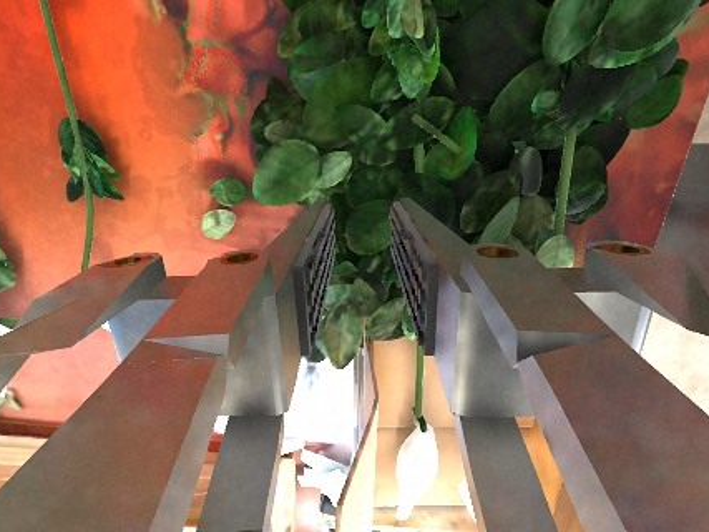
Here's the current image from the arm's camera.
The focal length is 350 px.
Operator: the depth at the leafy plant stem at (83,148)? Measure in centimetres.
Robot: 28.9cm
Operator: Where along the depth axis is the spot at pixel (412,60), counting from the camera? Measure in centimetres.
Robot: 20.0cm
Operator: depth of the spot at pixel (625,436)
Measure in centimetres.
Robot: 2.1cm
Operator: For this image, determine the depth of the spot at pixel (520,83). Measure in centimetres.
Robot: 20.8cm
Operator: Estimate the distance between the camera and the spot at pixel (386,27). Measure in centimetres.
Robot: 20.1cm
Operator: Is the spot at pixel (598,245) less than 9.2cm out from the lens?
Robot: Yes
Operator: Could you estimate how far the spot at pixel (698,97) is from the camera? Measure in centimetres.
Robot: 29.7cm
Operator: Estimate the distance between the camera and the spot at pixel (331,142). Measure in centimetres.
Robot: 20.9cm
